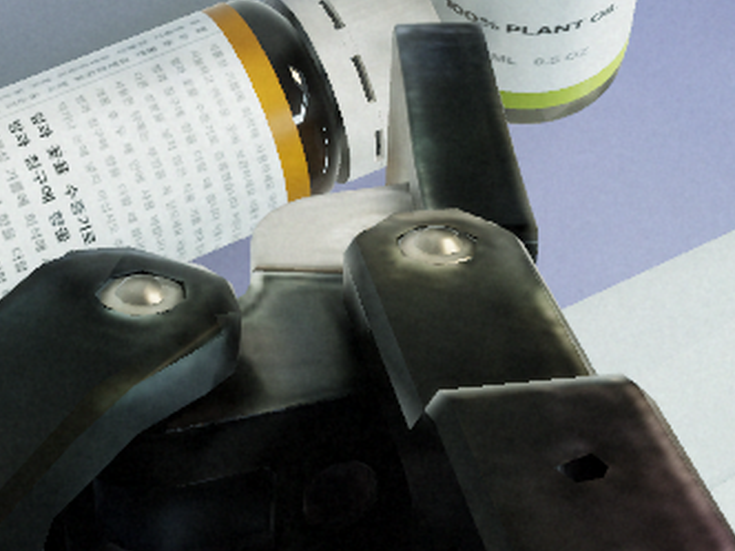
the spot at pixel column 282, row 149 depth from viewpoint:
7.8 inches
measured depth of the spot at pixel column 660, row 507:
3.7 inches
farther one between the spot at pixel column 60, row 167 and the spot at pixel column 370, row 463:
the spot at pixel column 60, row 167
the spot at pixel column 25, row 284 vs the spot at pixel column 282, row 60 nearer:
the spot at pixel column 25, row 284
